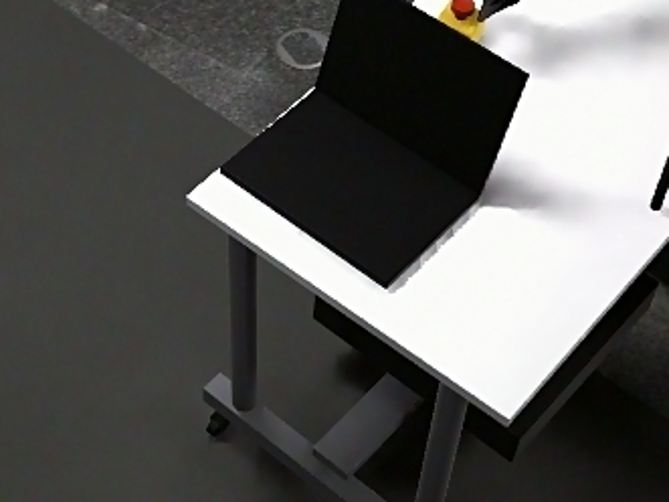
1. Let me check the distance from point x=39, y=387 to the laptop at x=350, y=158. Roughly is fine.
1.0 m
2. Which one is more in the foreground, the laptop at x=350, y=158 or point x=623, y=484?
The laptop at x=350, y=158
3. Point x=285, y=500 is how far from the camera? Roughly is fine.
2.9 m
4. What distance separates point x=330, y=130 from the camera? Roughly is fine.
2.4 m
5. What's the depth of point x=65, y=458 in this frame? Roughly is fine.
2.9 m
